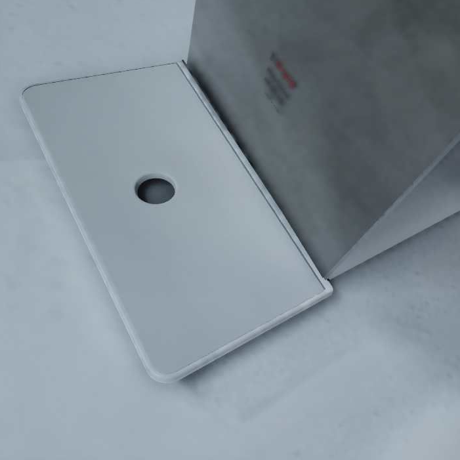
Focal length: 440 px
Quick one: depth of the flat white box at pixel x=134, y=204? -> It's about 22.4 cm away.
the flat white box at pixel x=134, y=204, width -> roughly 10.0 cm
